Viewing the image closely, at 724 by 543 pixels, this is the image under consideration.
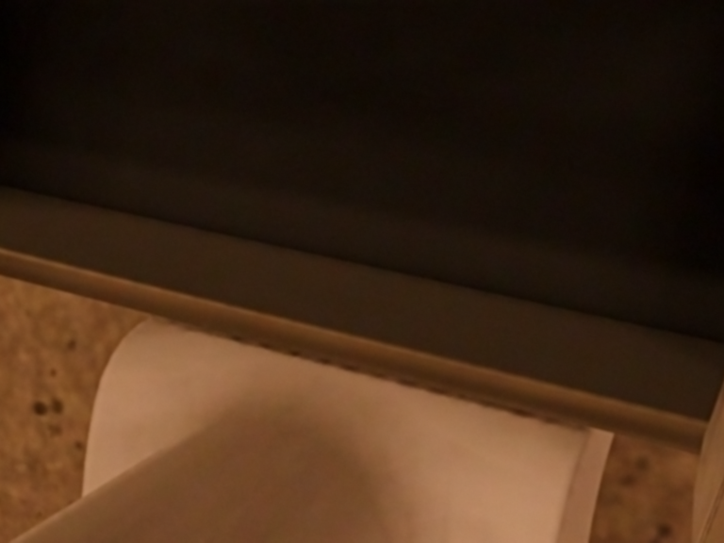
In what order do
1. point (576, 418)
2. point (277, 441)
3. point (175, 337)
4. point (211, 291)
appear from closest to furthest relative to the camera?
point (576, 418)
point (211, 291)
point (277, 441)
point (175, 337)

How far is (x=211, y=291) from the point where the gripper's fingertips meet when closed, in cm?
32.1

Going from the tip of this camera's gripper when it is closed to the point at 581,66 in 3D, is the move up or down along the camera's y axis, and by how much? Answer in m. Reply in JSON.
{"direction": "up", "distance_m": 0.113}

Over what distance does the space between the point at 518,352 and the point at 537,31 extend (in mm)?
181

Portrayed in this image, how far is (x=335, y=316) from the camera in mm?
434

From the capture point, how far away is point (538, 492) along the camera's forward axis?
0.61 metres

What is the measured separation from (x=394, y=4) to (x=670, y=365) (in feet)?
0.79

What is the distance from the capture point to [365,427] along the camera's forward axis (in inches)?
24.38

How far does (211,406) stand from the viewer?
65.0 centimetres

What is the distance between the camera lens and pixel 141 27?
58.3 cm

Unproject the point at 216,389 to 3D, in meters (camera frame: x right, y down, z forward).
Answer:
(-0.101, 0.082, 0.667)

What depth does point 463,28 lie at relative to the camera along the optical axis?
51.8 cm

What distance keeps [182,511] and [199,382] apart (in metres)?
0.22

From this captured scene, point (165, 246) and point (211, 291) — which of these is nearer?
point (211, 291)

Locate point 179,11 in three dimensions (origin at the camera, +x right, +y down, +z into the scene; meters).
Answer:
(-0.109, -0.155, 0.573)

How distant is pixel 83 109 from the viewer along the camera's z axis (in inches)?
23.82

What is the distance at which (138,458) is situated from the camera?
0.69 meters

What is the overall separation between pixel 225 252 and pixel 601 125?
0.21 meters

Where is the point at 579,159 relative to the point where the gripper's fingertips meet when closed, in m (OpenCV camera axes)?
(0.124, -0.066, 0.380)

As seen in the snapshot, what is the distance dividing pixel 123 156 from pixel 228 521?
0.815ft

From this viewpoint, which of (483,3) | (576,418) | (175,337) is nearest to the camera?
(576,418)

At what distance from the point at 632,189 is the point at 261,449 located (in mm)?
248

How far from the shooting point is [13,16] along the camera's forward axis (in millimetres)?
613

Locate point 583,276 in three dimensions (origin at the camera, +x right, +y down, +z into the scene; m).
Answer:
(0.116, 0.003, 0.516)

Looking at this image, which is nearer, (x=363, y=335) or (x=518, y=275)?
(x=363, y=335)

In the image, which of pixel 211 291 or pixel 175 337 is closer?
pixel 211 291

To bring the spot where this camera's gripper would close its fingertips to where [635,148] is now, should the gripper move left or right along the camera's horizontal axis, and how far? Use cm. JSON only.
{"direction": "right", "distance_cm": 15.0}
